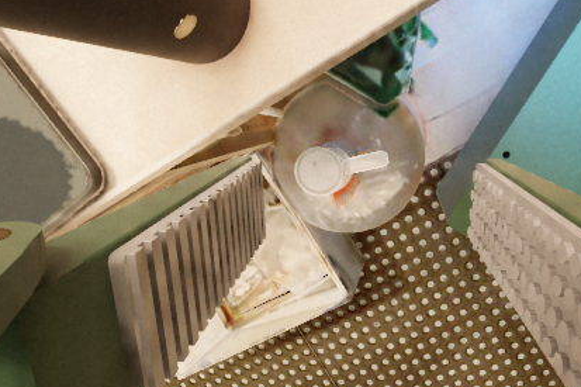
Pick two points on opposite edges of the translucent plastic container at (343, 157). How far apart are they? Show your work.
True size ≈ 24.6 cm
Opposite edges: (275, 138), (420, 179)
Size in the image = √((420 − 275)² + (179 − 138)²) = 151 px
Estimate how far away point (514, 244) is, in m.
0.08
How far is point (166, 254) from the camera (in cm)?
6.1
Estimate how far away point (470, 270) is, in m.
1.06
